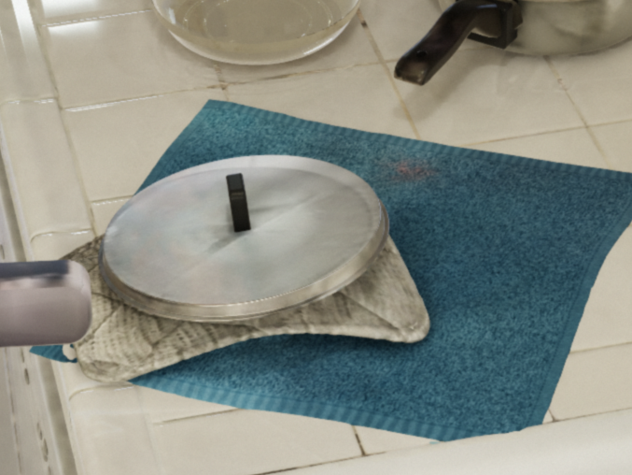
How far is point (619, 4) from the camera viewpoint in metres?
1.665

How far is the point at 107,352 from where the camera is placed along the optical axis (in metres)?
1.418

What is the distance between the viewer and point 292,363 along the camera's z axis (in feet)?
4.680

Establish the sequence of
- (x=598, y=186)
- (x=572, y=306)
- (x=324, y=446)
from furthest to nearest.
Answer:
(x=598, y=186), (x=572, y=306), (x=324, y=446)

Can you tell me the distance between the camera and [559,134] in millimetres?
1613

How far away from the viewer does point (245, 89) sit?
1664 mm

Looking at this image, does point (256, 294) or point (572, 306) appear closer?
point (256, 294)

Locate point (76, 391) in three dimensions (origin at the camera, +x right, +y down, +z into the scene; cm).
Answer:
(-13.9, 8.9, 140.9)

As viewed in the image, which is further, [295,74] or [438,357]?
[295,74]

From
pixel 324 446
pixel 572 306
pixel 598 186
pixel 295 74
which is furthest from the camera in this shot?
pixel 295 74

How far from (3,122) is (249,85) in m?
0.169

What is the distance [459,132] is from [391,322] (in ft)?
0.740

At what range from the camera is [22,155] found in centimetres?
160.1

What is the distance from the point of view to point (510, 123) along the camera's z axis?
5.326ft

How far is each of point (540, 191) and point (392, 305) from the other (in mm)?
171

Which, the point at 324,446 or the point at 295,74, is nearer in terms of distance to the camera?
the point at 324,446

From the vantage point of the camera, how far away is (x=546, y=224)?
1530 mm

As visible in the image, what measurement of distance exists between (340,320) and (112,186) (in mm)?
227

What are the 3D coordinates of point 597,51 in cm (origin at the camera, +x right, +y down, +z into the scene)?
(19.6, -12.9, 169.3)

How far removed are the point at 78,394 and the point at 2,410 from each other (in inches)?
55.96

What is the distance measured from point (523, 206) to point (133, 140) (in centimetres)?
26.6

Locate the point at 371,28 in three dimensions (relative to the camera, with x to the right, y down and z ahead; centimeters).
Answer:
(3.9, -14.8, 172.4)

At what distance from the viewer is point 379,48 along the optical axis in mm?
1703
